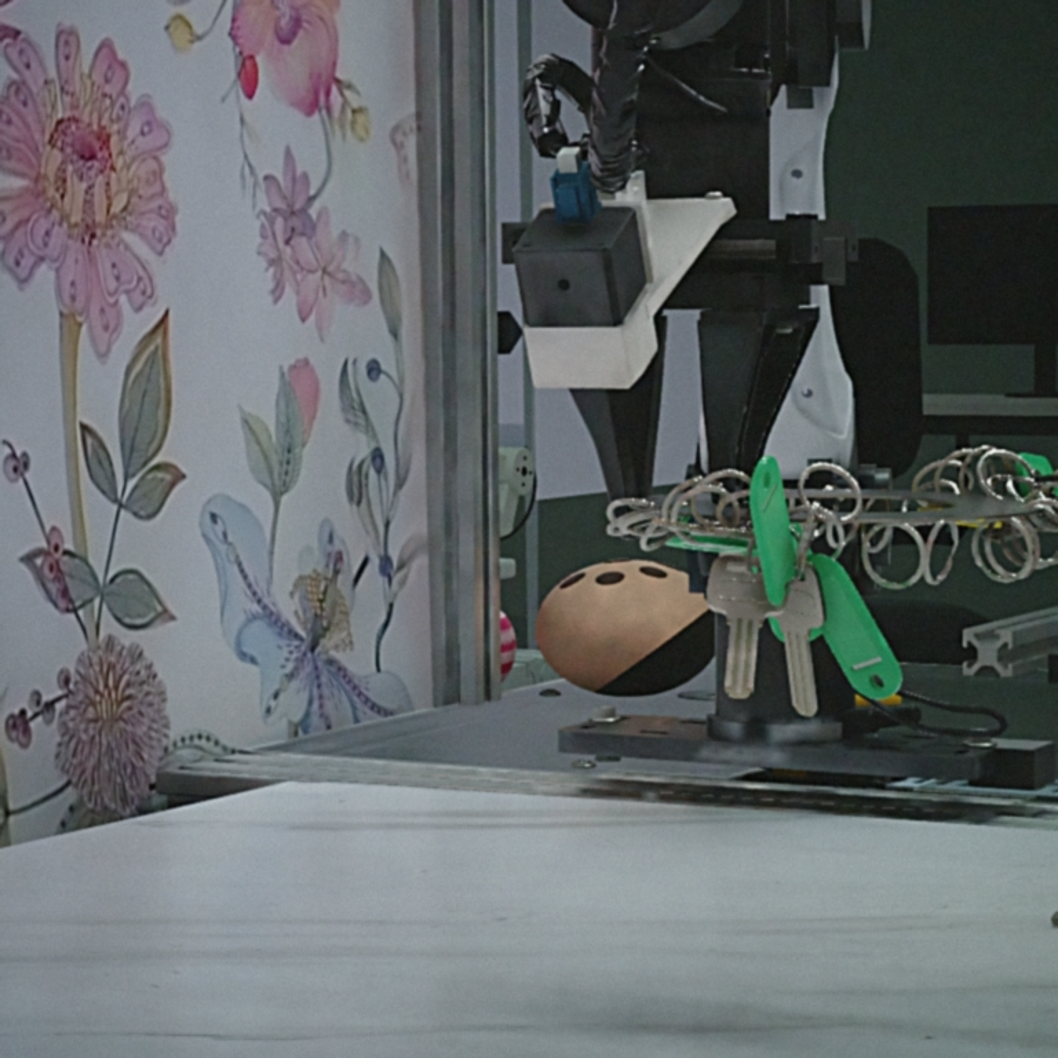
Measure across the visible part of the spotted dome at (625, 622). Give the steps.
True size ~ 7.9 cm
Opposite edges: (625, 558), (625, 696)
Apparent size = 696 - 558 = 138 px
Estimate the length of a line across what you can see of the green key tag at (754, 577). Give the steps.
True size ~ 2.5 cm
Opposite edges: (713, 560), (789, 592)
Apparent size = sqrt((789 - 713)**2 + (592 - 560)**2) = 82 px
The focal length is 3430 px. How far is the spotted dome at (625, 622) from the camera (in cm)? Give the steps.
Depth = focal length * true size / apparent size = 3430 * 7.9 / 138 = 196.4 cm
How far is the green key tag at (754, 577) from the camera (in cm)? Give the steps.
Depth = focal length * true size / apparent size = 3430 * 2.5 / 82 = 104.6 cm
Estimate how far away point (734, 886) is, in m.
1.284
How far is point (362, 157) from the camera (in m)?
1.805
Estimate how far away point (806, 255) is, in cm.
105.0
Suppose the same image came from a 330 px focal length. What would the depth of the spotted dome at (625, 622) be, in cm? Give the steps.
Depth = focal length * true size / apparent size = 330 * 7.9 / 138 = 18.9 cm
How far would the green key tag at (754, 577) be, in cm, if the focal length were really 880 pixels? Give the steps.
Depth = focal length * true size / apparent size = 880 * 2.5 / 82 = 26.8 cm
